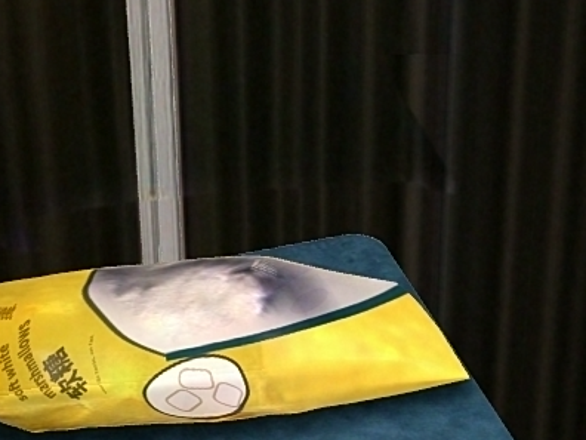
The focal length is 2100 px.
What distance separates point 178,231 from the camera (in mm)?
1624

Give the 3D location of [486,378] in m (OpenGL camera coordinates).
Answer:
(0.159, -0.130, -1.720)

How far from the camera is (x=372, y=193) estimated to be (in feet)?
5.304

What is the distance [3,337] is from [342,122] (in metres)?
0.415

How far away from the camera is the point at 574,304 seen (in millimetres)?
1680

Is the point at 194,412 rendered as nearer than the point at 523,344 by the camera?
Yes

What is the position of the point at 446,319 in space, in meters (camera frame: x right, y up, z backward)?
(0.123, -0.080, -1.686)

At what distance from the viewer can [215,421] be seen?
1282mm

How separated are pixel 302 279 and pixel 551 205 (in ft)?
1.193

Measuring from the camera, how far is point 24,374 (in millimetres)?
1229

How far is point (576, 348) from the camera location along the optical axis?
1.705m

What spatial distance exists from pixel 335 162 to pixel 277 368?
37.8 cm

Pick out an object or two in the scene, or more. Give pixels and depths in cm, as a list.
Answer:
- yellow bag (307, 328): 127.2 cm

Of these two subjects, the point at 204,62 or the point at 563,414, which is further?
the point at 563,414

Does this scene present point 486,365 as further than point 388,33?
Yes

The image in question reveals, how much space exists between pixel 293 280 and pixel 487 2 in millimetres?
320

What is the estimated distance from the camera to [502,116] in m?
1.581

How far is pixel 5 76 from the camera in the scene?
1.506 m
